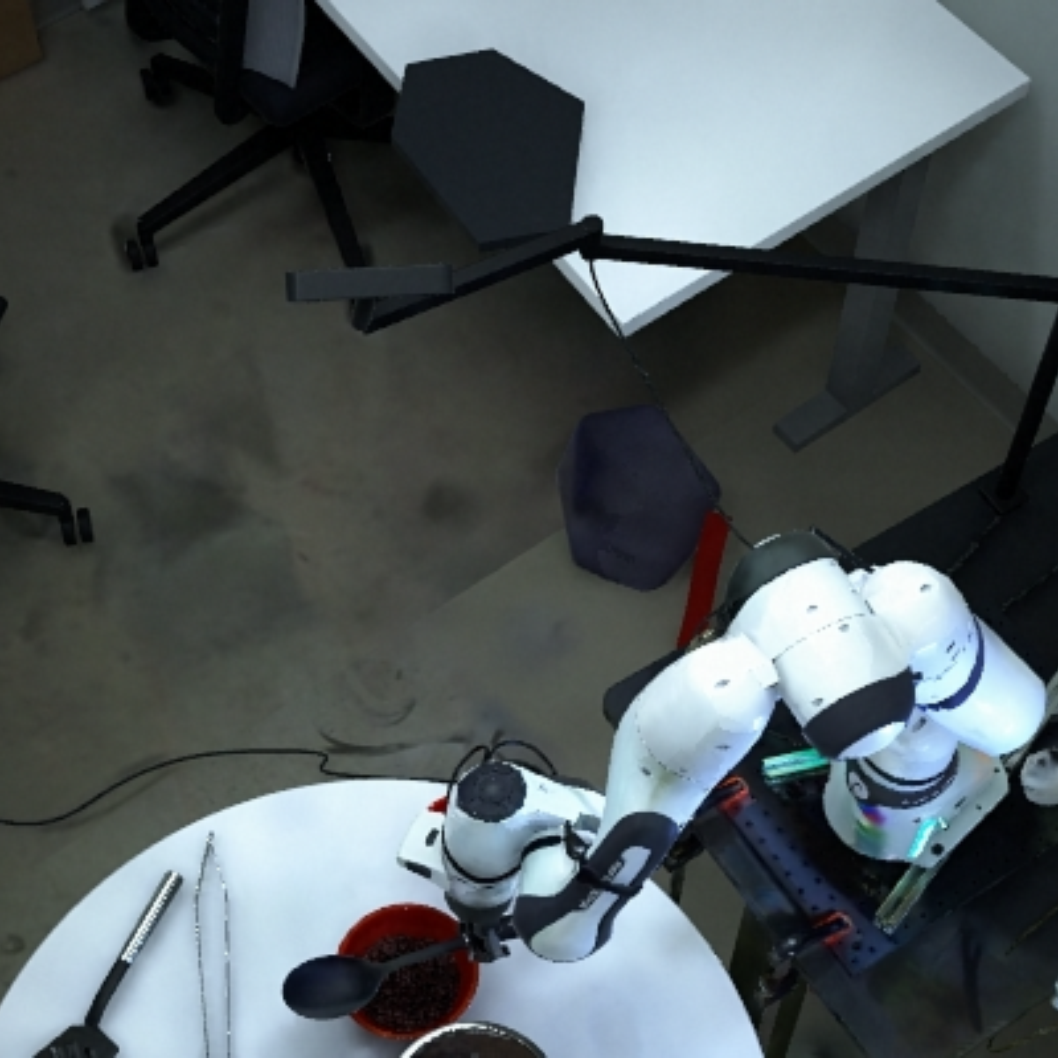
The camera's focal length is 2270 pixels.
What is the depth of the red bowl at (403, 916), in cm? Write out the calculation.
Physical span: about 12.4 cm
Edge pixels: (344, 937), (451, 916)
Apparent span = sqrt((451 - 344)^2 + (937 - 916)^2) = 109 px
Depth = focal length * physical span / apparent span = 2270 * 12.4 / 109 = 258.2 cm
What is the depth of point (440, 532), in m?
3.826
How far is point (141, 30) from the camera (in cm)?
383.8
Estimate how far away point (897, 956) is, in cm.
259.0
